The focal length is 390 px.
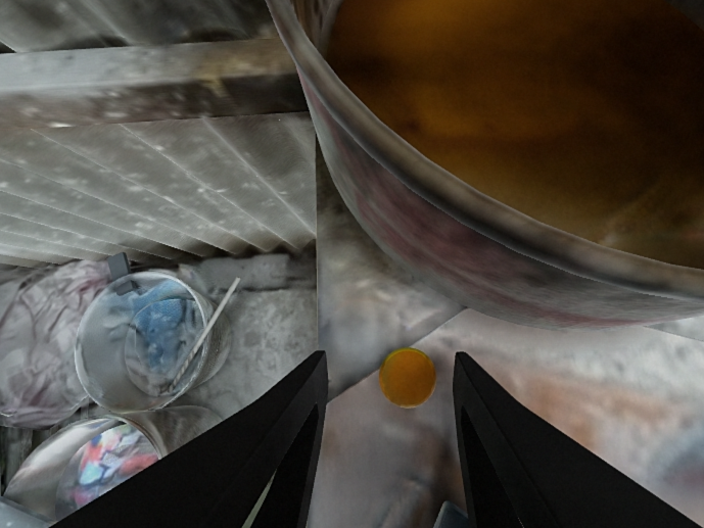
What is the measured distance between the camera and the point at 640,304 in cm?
7.0

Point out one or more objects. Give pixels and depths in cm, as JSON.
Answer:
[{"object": "orange bottle cap", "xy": [418, 381], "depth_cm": 11.8}, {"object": "grey bar", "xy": [19, 520], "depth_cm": 64.3}]

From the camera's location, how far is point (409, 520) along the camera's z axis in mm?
113

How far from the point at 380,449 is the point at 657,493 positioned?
0.268ft

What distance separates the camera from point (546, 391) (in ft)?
0.378

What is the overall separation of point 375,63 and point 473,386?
115 millimetres

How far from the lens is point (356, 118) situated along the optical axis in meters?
0.062

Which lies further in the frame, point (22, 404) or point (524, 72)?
point (22, 404)

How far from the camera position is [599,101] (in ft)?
0.406

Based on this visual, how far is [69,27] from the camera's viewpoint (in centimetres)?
28.0

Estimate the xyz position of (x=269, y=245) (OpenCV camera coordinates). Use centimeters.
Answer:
(-18.7, -4.6, 94.4)

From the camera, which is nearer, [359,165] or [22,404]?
[359,165]

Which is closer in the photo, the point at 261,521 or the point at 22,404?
the point at 261,521

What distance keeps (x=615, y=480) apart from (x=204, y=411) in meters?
0.959

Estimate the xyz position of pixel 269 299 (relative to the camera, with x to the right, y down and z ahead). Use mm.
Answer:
(-191, 84, 972)

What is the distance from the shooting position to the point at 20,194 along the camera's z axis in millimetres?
537

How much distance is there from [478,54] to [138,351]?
35.41 inches

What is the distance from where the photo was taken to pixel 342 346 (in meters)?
0.130
